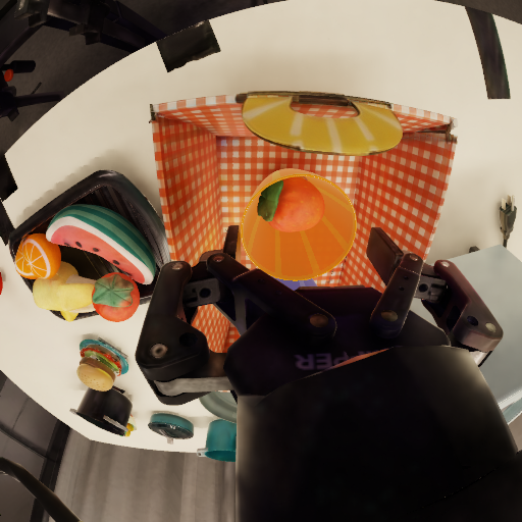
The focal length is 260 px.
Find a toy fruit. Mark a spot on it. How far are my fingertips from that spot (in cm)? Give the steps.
Where the fingertips would meet: pixel (304, 230), depth ~ 17.3 cm
Toy fruit: pixel (291, 195), depth ~ 18.3 cm
Forward = object depth - fingertip depth = 18.3 - 17.3 = 1.0 cm
Right of the fingertips ~ -0.8 cm
Down from the fingertips ~ -2.7 cm
Total distance = sqrt(forward**2 + right**2 + down**2) = sqrt(1.0**2 + (-0.8)**2 + (-2.7)**2) = 3.0 cm
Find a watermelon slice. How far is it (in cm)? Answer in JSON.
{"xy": [115, 238], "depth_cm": 21.5}
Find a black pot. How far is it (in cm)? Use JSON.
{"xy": [112, 415], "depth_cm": 38.0}
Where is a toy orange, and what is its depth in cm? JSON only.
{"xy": [41, 255], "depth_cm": 20.5}
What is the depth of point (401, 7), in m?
0.13
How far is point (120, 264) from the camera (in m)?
0.23
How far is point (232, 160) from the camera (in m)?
0.21
